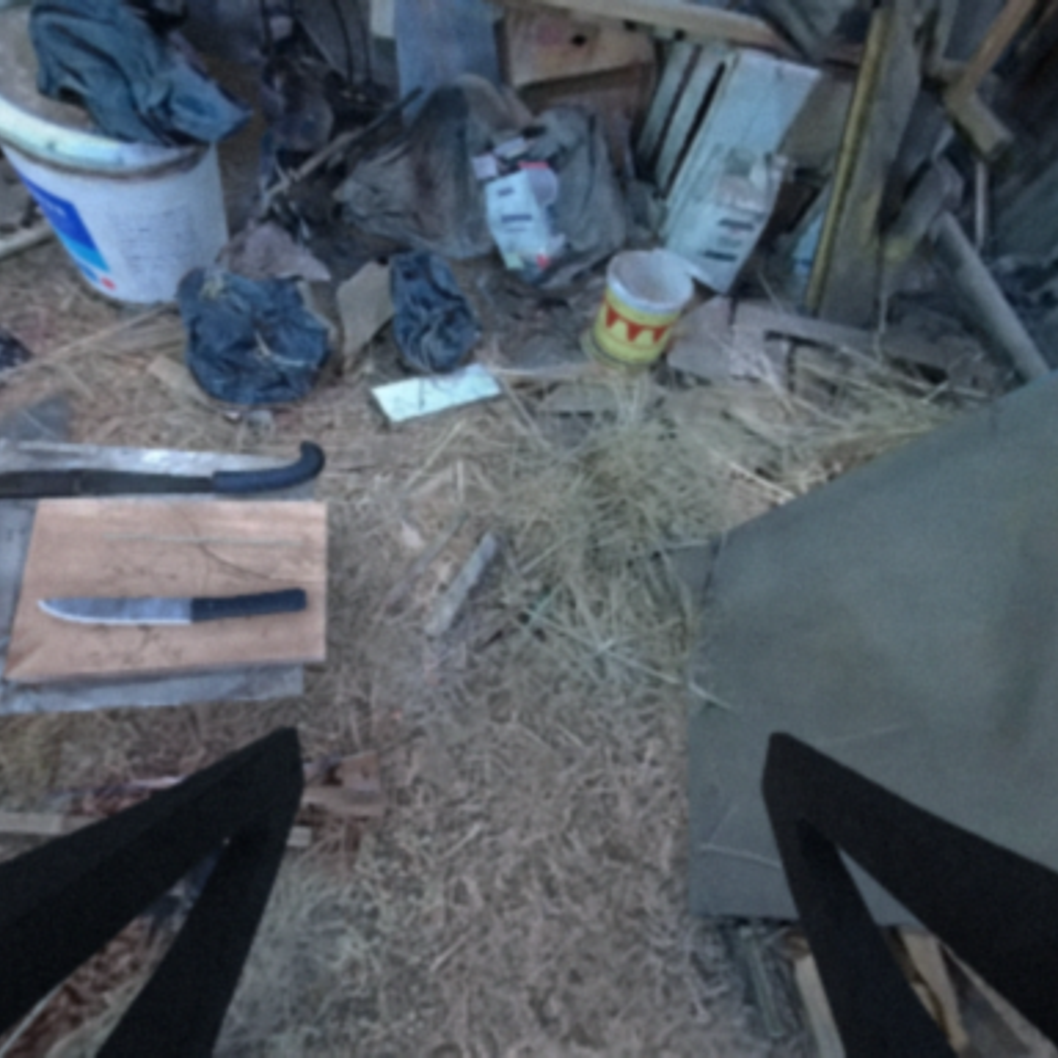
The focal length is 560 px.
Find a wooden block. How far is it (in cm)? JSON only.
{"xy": [95, 557], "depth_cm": 60.0}
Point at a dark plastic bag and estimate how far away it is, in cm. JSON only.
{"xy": [221, 315], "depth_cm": 90.0}
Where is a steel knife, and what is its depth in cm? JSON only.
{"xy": [108, 610], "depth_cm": 57.8}
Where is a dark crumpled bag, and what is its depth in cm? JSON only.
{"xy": [111, 61], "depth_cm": 71.4}
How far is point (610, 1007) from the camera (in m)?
0.689
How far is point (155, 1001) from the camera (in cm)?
7.8
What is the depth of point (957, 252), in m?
1.451
